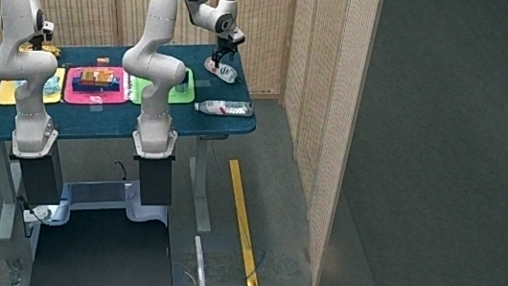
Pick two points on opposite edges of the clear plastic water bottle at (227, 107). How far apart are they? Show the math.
Actual size ~ 23.9 cm
Edges: (198, 106), (252, 109)
Size in the image = sqrt((252 - 198)**2 + (109 - 106)**2) = 54 px
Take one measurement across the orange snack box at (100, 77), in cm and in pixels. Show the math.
Actual size ~ 15.8 cm
Edges: (78, 76), (113, 78)
Size in the image = sqrt((113 - 78)**2 + (78 - 76)**2) = 35 px
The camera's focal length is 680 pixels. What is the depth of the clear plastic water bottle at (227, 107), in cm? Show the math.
Depth = focal length * actual size / size in the image = 680 * 23.9 / 54 = 301.0 cm
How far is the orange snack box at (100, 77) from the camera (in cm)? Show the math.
Depth = focal length * actual size / size in the image = 680 * 15.8 / 35 = 307.0 cm
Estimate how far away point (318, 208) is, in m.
3.184
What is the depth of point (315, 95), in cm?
335.6
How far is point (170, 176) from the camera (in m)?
2.935
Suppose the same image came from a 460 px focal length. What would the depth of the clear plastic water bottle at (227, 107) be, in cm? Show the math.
Depth = focal length * actual size / size in the image = 460 * 23.9 / 54 = 203.6 cm
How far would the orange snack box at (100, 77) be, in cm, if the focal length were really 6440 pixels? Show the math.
Depth = focal length * actual size / size in the image = 6440 * 15.8 / 35 = 2907.2 cm
